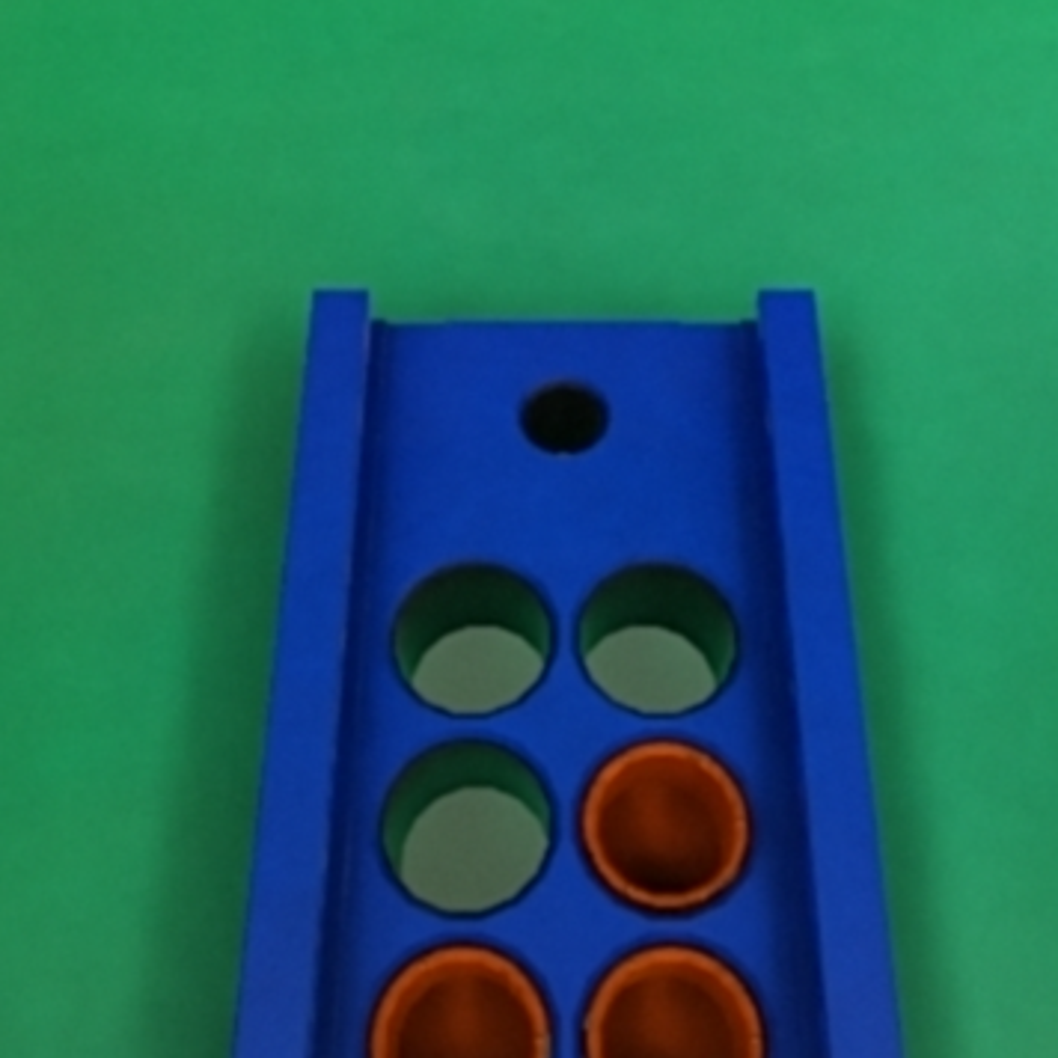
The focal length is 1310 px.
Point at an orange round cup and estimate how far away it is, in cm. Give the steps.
Pixel: (485, 1026)
Edge pixels: (372, 1043), (546, 1043)
Size in pixels = 546 - 372 = 174 px
Physical size ≈ 1.7 cm
Depth = focal length × physical size / size in pixels = 1310 × 1.7 / 174 = 12.8 cm
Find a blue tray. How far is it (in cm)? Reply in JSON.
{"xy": [509, 637], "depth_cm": 16.9}
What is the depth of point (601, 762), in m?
0.141
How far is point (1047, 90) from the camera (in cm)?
21.9
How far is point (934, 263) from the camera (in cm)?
20.2
